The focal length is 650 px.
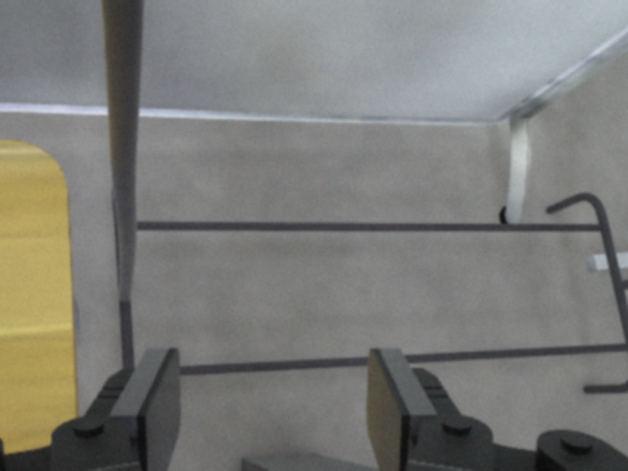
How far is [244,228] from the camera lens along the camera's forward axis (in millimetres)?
1106

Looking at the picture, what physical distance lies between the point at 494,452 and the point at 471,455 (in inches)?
0.51

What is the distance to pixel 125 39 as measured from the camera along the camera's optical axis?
0.304 meters

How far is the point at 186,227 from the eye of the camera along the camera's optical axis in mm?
1077

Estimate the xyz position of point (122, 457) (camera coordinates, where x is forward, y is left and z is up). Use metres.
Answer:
(0.100, 0.030, -0.034)

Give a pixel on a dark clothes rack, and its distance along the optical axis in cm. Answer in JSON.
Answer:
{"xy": [125, 136], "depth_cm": 41.6}

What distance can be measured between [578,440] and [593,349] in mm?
1246

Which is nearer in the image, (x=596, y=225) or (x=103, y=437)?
(x=103, y=437)

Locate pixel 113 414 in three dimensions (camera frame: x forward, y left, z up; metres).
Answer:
(0.115, 0.036, -0.032)

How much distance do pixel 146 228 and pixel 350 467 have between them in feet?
1.618

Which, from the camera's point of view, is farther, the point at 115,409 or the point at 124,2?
the point at 124,2

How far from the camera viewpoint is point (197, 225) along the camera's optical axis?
108.2 centimetres

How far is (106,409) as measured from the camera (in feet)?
0.412

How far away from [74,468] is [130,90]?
29.3 cm

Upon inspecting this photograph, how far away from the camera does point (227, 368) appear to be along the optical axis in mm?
1038

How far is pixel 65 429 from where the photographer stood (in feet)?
0.353

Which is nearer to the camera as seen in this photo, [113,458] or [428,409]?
[113,458]

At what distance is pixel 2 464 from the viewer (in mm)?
101
